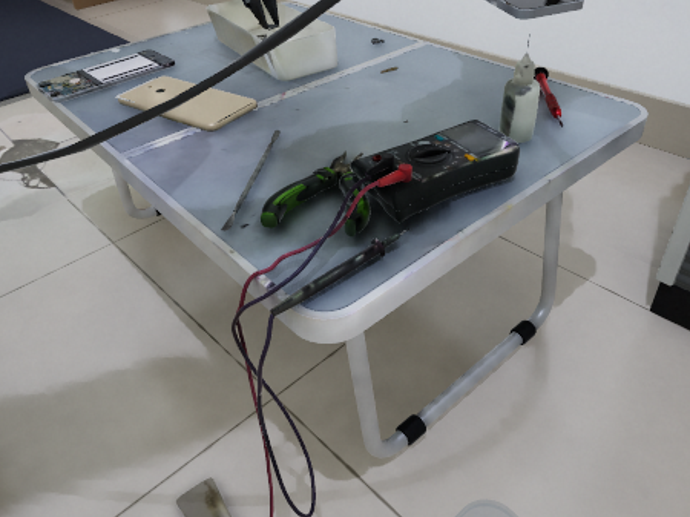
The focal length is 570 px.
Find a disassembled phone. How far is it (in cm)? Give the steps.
Pixel: (135, 66)
Edge pixels: (44, 93), (168, 56)
Size in the image = sqrt((168 - 44)^2 + (93 - 56)^2) = 129 px
Actual size: about 15.4 cm
Distance from the camera = focal length * actual size / size in the image = 570 * 15.4 / 129 = 68.0 cm
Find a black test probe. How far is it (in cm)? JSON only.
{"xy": [338, 275], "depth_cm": 37.0}
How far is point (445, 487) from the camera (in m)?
0.53
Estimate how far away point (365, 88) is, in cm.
62.9
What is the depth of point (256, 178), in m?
0.49
